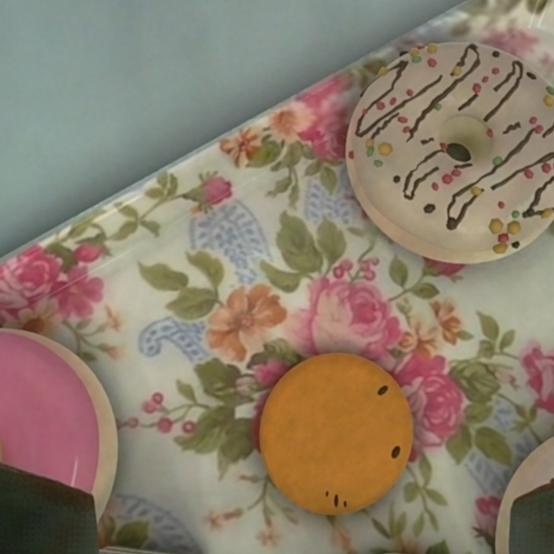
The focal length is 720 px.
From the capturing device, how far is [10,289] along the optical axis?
221 millimetres

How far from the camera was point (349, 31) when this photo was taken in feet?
0.840

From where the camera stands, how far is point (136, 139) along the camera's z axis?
0.246 metres

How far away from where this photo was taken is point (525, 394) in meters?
0.219

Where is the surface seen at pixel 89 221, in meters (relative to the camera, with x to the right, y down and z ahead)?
(-0.057, -0.017, 0.220)

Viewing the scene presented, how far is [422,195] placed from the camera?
208 millimetres

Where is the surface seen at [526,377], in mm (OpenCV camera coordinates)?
(76, 30, 220)

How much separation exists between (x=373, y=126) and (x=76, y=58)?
11.2 cm

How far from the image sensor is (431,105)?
0.215 m

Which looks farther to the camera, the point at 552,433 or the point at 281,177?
the point at 281,177

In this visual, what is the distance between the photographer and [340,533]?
21.0 centimetres

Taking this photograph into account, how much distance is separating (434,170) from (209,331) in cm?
8.4

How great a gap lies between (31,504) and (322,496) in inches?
5.08

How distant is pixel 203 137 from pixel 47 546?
0.173 m

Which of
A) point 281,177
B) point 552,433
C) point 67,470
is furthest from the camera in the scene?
point 281,177

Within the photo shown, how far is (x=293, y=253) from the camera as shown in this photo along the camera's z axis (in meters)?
0.231

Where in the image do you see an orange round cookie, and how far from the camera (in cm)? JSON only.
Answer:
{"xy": [335, 406], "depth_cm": 21.1}

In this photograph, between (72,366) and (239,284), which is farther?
(239,284)
